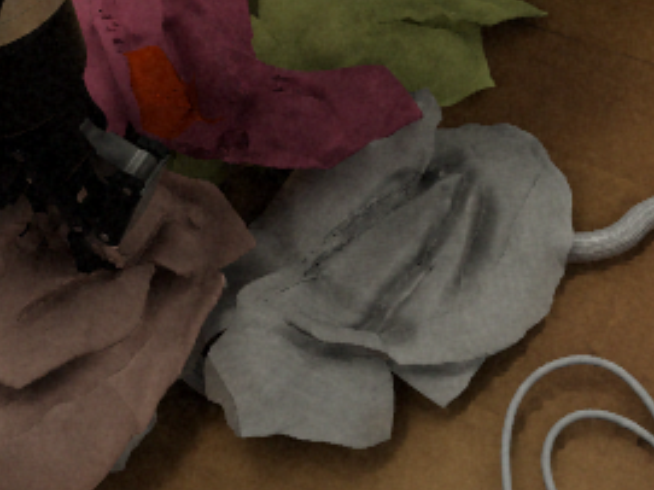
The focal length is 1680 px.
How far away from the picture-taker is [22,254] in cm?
78.1

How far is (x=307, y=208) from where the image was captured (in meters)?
0.82

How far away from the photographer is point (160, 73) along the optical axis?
33.15 inches

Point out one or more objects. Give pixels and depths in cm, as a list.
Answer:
- white cloth [368,269]: 79.0 cm

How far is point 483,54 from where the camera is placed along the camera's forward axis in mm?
909

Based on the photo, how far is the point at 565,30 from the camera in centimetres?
91.8

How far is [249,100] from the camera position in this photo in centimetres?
82.8

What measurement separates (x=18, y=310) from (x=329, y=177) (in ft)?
0.56

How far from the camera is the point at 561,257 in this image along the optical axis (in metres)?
0.81

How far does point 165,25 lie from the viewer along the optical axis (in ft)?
2.83

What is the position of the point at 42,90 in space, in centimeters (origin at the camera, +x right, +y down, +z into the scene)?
(-11.1, -6.0, 65.7)

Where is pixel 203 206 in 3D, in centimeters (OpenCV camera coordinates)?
(-6.0, -1.9, 81.3)
